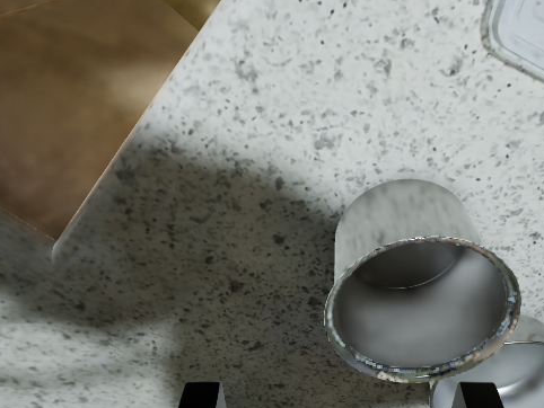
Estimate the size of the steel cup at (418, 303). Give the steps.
Actual size ≈ 12.0 cm
Opposite edges: (347, 207), (468, 370)
Size in the image = √((468 - 347)² + (370 - 207)²) = 203 px
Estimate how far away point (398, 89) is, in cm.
26.4
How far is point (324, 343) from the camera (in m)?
0.382
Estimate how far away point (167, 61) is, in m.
0.745
